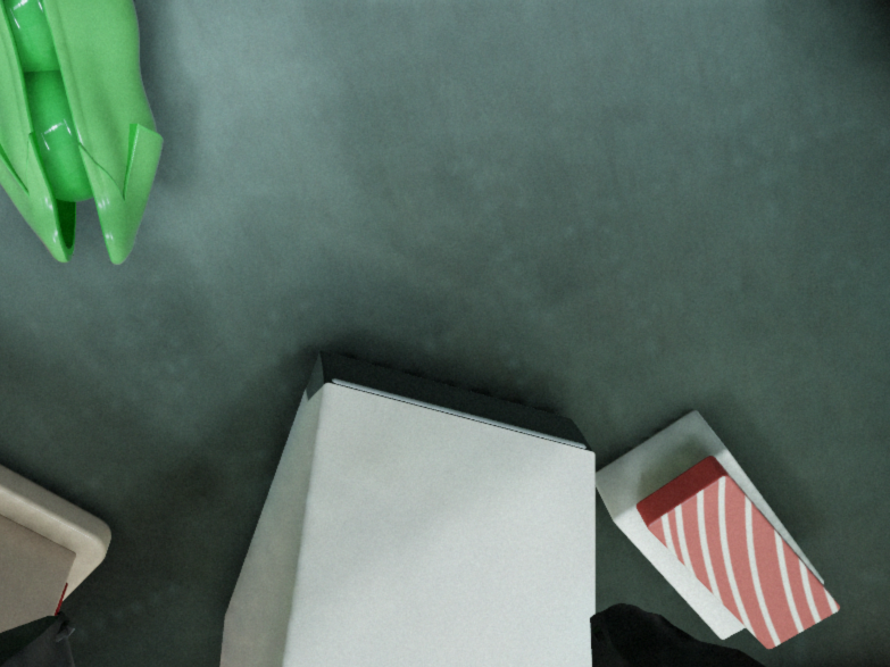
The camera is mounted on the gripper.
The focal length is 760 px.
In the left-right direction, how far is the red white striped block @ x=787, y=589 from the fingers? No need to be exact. 12 cm to the right.
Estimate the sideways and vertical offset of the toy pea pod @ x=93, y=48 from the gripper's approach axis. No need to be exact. 5 cm to the left; 6 cm up.
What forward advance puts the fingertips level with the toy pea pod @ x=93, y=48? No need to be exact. 8 cm.
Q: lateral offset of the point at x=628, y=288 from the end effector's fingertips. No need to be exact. 7 cm to the right.
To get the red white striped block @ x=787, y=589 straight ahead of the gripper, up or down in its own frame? Down.
